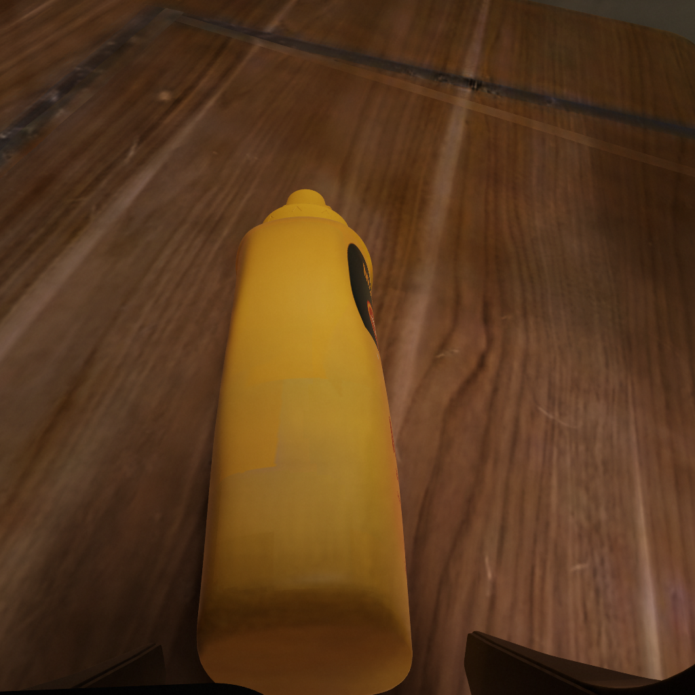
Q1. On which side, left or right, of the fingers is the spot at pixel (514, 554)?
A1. Right!

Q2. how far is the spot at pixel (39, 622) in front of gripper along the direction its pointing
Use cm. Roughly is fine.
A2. Something like 4 cm.

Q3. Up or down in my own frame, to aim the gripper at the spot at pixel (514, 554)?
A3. In the tool frame, pointing straight at the spot at pixel (514, 554) requires the gripper to move down.

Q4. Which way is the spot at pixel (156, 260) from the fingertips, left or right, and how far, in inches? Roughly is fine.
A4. For the spot at pixel (156, 260): 3 in to the left.

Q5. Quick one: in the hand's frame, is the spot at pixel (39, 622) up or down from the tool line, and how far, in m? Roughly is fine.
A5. The up/down offset of the spot at pixel (39, 622) from the tool axis, in the gripper's own frame, is 0.03 m down.

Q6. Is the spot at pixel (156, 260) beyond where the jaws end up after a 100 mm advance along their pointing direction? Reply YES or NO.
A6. YES

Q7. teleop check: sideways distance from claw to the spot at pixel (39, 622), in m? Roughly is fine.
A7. Roughly 0.09 m to the left for the spot at pixel (39, 622).

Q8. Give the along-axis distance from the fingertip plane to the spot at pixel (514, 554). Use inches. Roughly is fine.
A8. 3 in or so.

